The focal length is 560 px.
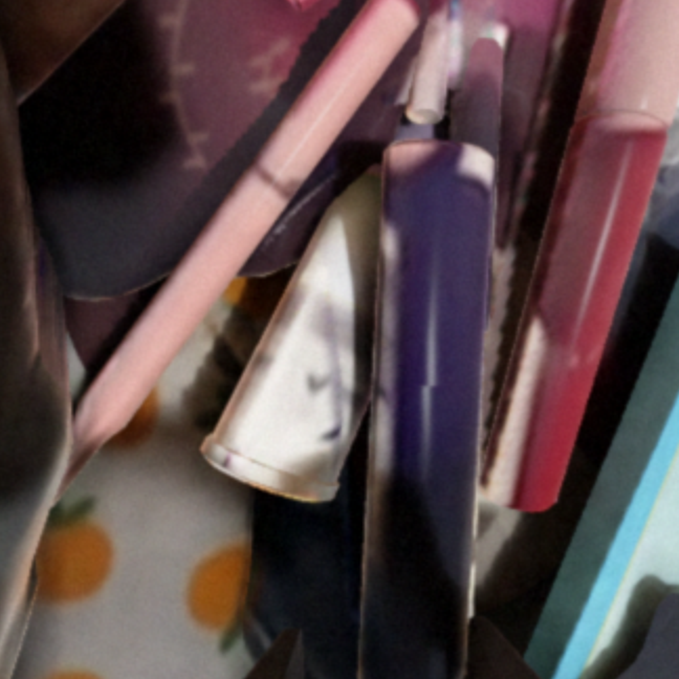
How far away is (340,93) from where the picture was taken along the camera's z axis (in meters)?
0.100

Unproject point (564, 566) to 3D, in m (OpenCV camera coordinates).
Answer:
(0.046, 0.046, 0.106)

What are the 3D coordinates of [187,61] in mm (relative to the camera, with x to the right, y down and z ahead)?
(-24, -44, 98)

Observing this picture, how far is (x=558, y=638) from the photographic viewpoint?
0.323ft

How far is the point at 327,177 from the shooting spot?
10.8cm

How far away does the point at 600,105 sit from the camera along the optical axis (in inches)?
3.58

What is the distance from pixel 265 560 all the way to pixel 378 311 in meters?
0.063

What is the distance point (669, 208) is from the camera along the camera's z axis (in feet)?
0.414

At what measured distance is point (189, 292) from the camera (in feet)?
0.344

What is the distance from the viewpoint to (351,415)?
0.103 m

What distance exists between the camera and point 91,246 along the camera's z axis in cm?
10.4
